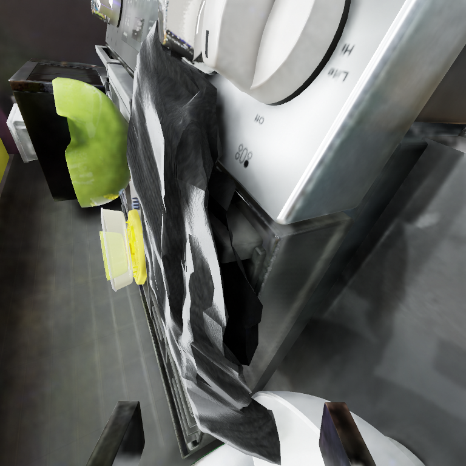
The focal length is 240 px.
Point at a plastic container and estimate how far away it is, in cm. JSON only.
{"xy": [124, 270], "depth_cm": 45.6}
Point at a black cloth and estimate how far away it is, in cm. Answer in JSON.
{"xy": [166, 102], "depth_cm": 13.9}
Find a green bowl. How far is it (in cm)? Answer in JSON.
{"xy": [100, 158], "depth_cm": 31.9}
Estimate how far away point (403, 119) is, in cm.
9.6
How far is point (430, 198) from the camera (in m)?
0.122
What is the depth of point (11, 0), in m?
0.909
